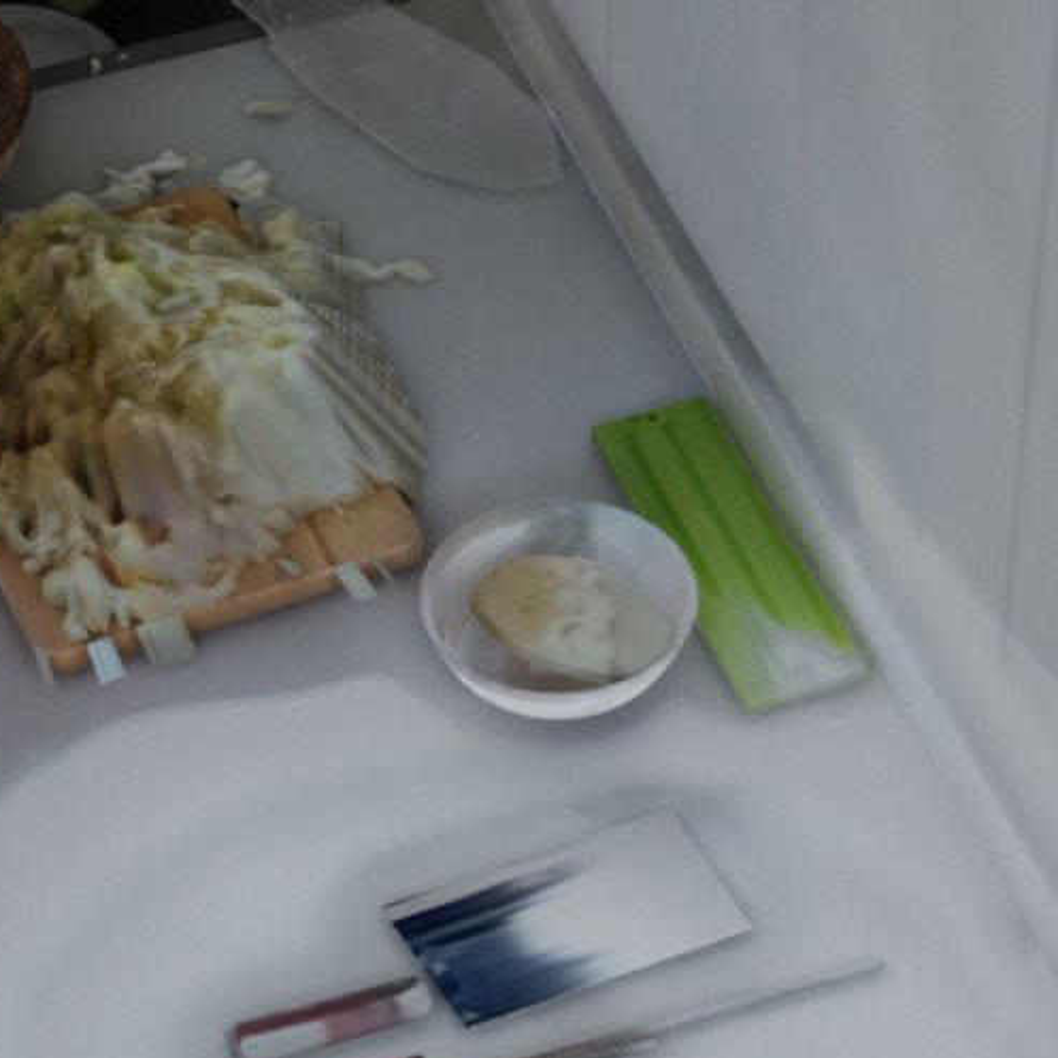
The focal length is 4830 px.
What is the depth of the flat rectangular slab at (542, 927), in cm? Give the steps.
True span ≈ 17.5 cm
Edges: (423, 968), (713, 869)
Apparent span = √((713 − 423)² + (968 − 869)²) = 306 px
Depth = focal length × true span / apparent span = 4830 × 17.5 / 306 = 276.2 cm
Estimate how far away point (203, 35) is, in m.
3.217
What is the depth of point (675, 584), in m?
2.789
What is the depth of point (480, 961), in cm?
265.3
